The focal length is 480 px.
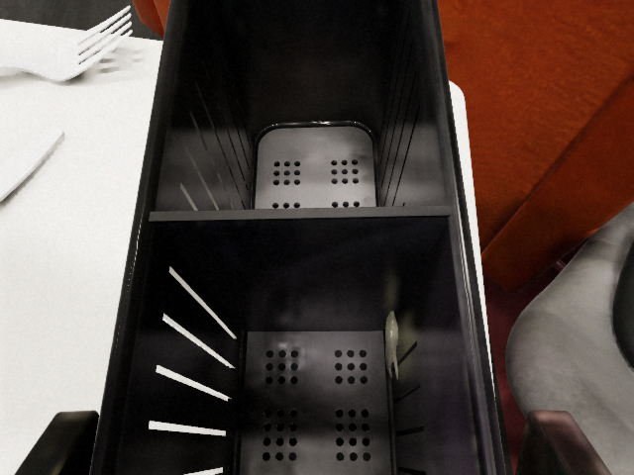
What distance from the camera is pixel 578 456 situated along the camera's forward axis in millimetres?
79

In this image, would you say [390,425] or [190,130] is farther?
[390,425]

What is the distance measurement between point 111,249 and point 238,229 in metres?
0.135

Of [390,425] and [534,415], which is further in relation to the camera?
[390,425]

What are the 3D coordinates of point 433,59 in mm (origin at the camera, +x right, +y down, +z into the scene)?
(25, -38, 101)

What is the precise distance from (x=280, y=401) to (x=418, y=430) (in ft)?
0.170

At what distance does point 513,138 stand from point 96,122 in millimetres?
406

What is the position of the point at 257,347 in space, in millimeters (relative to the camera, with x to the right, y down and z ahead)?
(-22, 40, 173)

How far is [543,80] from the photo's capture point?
421mm

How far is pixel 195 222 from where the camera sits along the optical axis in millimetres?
90

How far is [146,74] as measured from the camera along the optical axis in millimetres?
245

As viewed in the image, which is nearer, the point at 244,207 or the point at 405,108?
the point at 405,108

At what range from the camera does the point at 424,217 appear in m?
0.088

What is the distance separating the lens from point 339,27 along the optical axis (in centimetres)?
16.3

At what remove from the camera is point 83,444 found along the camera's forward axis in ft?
0.280

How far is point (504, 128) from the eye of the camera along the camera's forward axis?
491 mm
